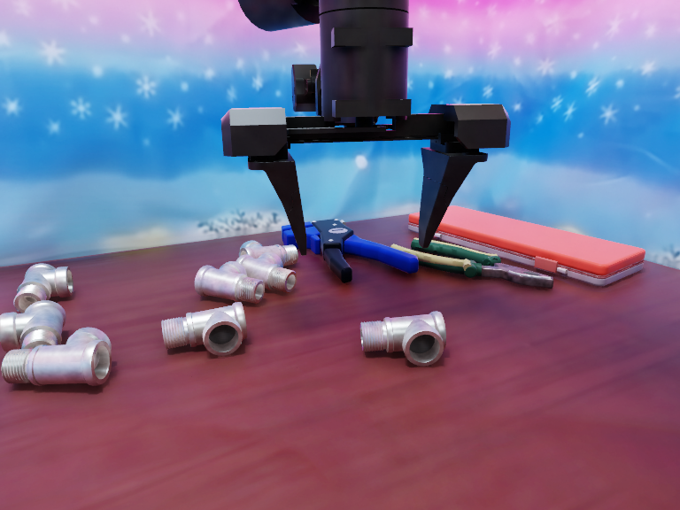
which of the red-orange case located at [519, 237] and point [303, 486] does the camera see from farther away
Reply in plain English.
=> Farther: the red-orange case located at [519, 237]
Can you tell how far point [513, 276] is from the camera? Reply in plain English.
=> It's about 456 mm away.
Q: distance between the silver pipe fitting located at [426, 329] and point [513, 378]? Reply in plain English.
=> The distance is about 59 mm.
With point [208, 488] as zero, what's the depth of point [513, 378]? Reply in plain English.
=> The gap is 86 mm.
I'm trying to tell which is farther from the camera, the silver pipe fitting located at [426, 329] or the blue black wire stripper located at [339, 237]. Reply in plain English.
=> Farther: the blue black wire stripper
